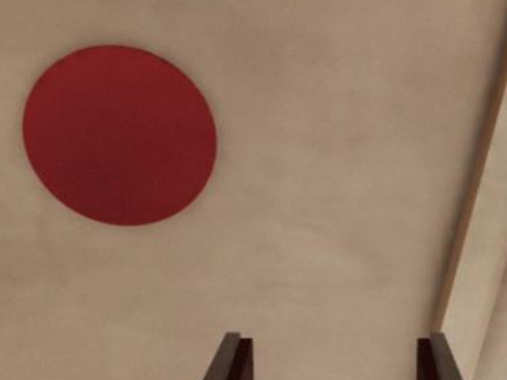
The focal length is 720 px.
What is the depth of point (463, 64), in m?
0.319
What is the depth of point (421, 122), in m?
0.328
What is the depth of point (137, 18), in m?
0.313
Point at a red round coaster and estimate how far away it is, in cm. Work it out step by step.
Position in the image: (118, 127)
Edges: (31, 91), (209, 180)
Span in the image = sqrt((209 - 31)^2 + (180 - 91)^2) = 199 px
Real span: about 8.8 cm
Distance from the camera = focal length * real span / span in the image = 720 * 8.8 / 199 = 31.8 cm
